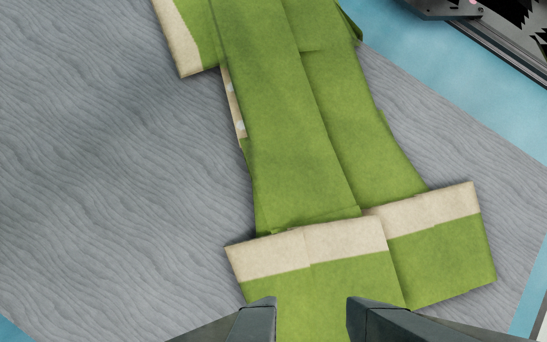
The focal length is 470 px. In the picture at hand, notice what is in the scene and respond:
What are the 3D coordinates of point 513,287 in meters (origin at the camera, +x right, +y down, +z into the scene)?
(0.193, 0.094, 0.377)

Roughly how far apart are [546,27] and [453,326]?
2.293 feet

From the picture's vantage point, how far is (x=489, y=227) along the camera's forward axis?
1.294 feet

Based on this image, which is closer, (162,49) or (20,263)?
(20,263)

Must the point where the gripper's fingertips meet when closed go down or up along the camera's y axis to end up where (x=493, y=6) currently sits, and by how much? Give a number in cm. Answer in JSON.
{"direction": "up", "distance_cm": 5.2}

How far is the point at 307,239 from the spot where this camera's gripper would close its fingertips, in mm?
166

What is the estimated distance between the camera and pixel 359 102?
41.3cm

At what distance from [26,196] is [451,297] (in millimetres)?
321

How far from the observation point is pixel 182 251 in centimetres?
33.7

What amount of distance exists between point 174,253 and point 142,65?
161mm

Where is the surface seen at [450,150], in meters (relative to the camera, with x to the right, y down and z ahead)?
(0.158, -0.018, 0.418)

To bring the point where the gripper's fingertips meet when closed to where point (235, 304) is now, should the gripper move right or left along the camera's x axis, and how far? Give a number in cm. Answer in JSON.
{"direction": "left", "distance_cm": 4.1}

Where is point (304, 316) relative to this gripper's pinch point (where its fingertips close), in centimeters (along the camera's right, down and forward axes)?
(0.7, 5.1, 14.7)

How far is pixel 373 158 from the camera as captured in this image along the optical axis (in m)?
0.39

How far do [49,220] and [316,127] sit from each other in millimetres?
212

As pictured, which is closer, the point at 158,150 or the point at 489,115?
the point at 158,150

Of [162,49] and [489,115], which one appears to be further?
[489,115]

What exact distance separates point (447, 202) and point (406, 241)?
2.13 inches

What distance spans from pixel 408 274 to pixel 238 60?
22.0 cm

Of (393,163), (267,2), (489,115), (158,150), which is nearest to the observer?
(158,150)

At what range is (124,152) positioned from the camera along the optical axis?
1.171 feet

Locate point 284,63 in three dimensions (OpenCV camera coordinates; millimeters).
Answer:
(9, -92, 402)

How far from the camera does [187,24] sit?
405mm

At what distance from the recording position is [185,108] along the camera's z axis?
0.38m

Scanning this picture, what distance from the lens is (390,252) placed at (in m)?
0.36

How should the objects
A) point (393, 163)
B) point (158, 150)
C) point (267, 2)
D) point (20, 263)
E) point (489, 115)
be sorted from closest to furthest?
point (20, 263), point (158, 150), point (393, 163), point (267, 2), point (489, 115)

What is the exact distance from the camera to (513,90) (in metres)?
0.61
